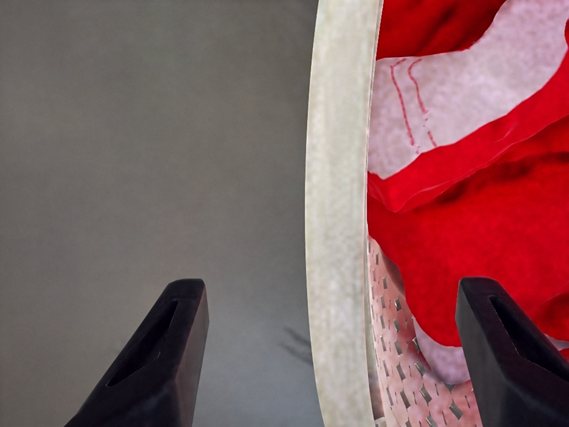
1. How far would I have to move to get from the spot at pixel column 426, row 177 to the spot at pixel column 465, row 382 in a straight line, in centimetres?
10.5 cm.
2. 24 cm — is the spot at pixel column 545, row 49 closer than that to the camera? Reply YES or NO.
YES.
3. Based on this photo, what's the distance between the spot at pixel column 218, row 15 and the spot at pixel column 308, row 8, in centimetres?
3.7 cm.
4. Tell me whether the spot at pixel column 218, row 15 is closer to the camera than the spot at pixel column 426, row 177. Reply YES or NO.
NO.
5. Is it the spot at pixel column 490, row 233 or the spot at pixel column 308, row 8 that's farther from the camera?
The spot at pixel column 308, row 8.
6. Figure out whether the spot at pixel column 465, row 382 or the spot at pixel column 517, row 21 is nearer the camera.
The spot at pixel column 517, row 21.
7. From the spot at pixel column 545, row 49, how far is the spot at pixel column 490, row 233, in centimetres?
6.4 cm.
